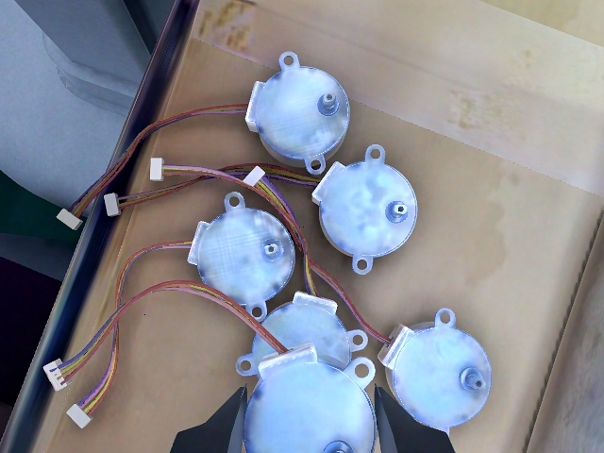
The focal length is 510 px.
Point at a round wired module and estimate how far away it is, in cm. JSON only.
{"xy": [360, 223], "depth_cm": 19.2}
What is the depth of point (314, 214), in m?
0.211
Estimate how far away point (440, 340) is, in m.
0.189
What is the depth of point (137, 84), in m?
0.623
